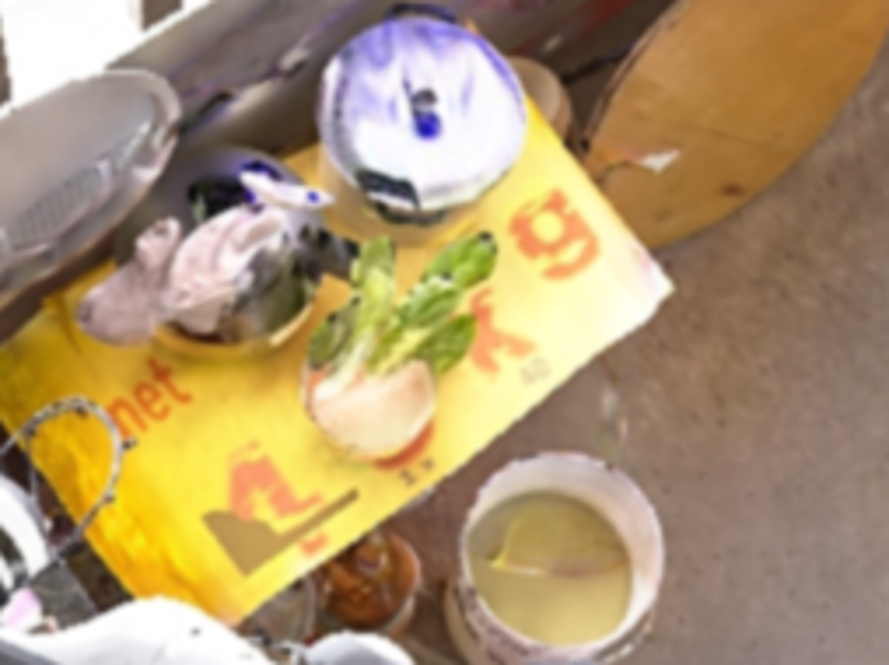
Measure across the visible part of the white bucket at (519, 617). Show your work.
Actual size ≈ 29.1 cm
Opposite edges: (458, 547), (657, 597)
Apparent size = √((657 − 458)² + (597 − 547)²) = 205 px
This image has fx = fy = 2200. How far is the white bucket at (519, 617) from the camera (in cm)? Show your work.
Distance from the camera = focal length × actual size / apparent size = 2200 × 29.1 / 205 = 312.3 cm
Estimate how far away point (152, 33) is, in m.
2.645
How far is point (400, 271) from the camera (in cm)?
306.4
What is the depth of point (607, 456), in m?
3.578
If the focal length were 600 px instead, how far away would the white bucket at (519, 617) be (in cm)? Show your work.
Distance from the camera = focal length × actual size / apparent size = 600 × 29.1 / 205 = 85.2 cm
